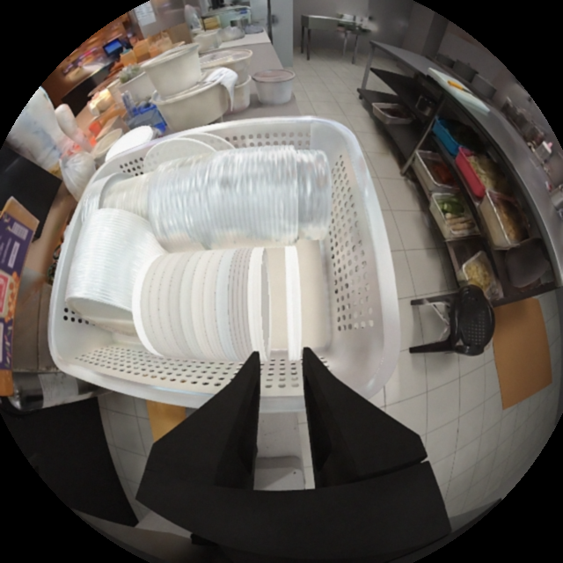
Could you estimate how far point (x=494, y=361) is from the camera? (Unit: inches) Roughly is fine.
38

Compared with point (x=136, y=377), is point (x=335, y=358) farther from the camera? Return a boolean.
True

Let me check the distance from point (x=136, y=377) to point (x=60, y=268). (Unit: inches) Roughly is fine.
8

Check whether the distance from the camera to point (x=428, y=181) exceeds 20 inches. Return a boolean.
True

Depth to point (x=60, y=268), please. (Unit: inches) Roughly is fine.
8

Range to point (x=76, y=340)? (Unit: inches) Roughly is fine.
8

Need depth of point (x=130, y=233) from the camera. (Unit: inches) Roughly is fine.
8

